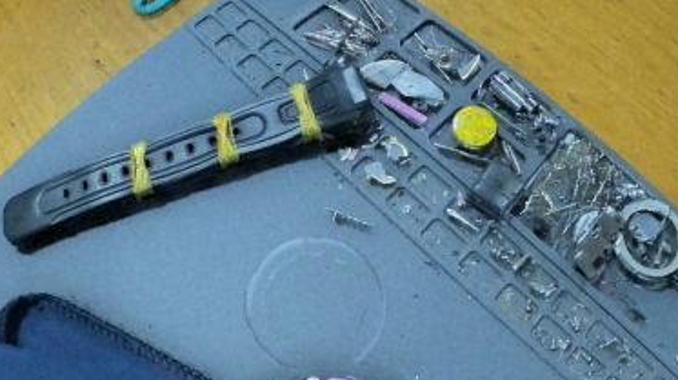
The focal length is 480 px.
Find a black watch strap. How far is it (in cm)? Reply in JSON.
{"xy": [293, 117], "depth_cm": 14.6}
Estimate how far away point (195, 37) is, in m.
0.175
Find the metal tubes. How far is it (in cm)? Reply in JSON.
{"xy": [506, 84], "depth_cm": 15.5}
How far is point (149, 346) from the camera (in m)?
0.121
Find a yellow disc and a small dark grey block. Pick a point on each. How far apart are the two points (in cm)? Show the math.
Yellow disc: pixel (475, 126), depth ≈ 14.5 cm
Small dark grey block: pixel (498, 193), depth ≈ 13.8 cm
Offset in the image plane ≈ 2.1 cm
Depth offset = 14.5 - 13.8 = 0.7 cm
Distance = sqrt(offset in the image plane^2 + depth offset^2) = sqrt(2.1^2 + 0.7^2) = 2.2 cm
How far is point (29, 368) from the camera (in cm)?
11.2
